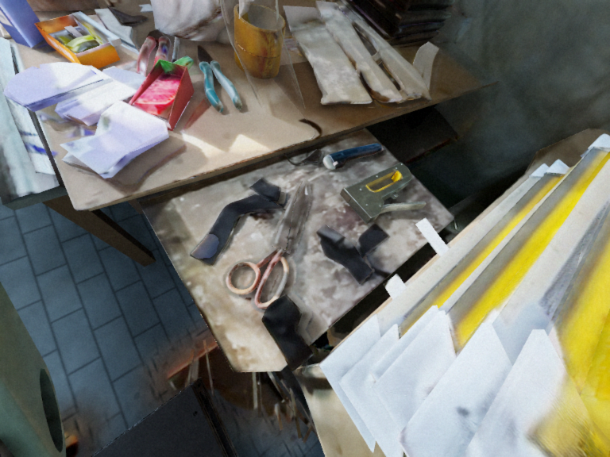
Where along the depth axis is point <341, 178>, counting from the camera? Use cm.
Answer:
40.1 centimeters.
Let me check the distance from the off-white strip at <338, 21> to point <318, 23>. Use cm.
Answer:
Close to 5.9 centimeters.
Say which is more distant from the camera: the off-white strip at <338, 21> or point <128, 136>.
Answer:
The off-white strip at <338, 21>, I'd say.
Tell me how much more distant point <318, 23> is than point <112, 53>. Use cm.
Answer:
I'd say 20.1 centimeters.
